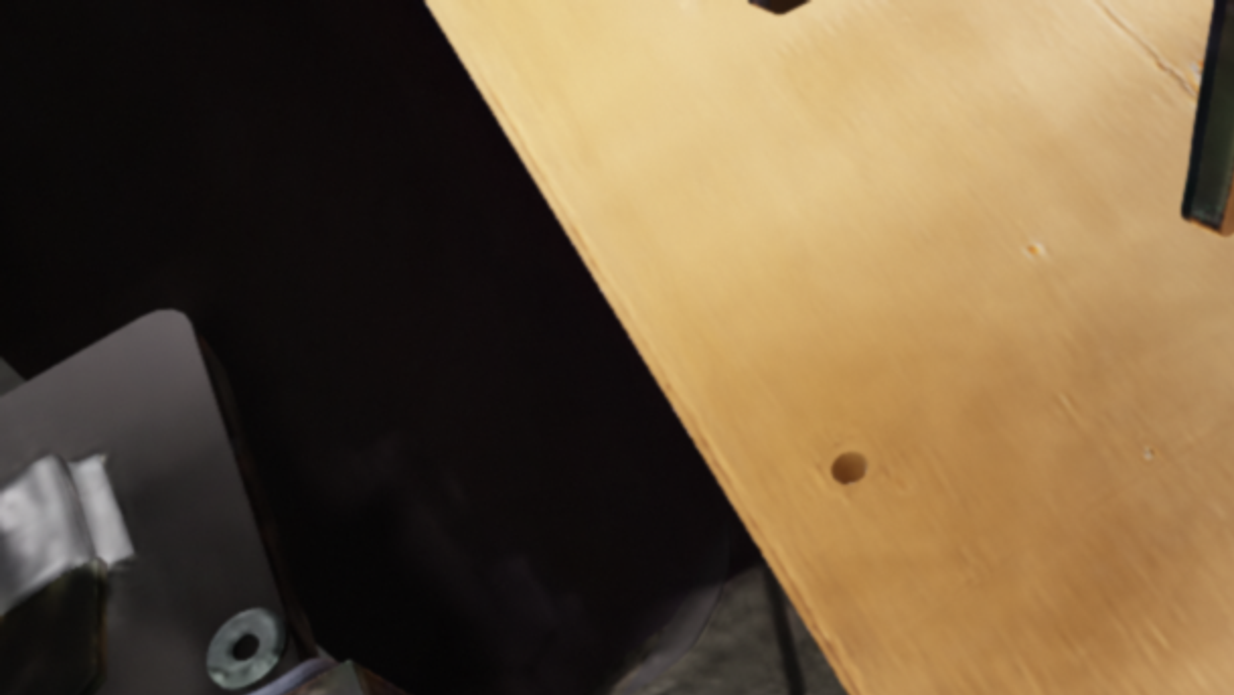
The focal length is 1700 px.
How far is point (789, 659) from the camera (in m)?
1.346
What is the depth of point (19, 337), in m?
0.884
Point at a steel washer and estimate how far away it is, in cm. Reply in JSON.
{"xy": [246, 623], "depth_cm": 41.7}
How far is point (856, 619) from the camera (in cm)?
34.9
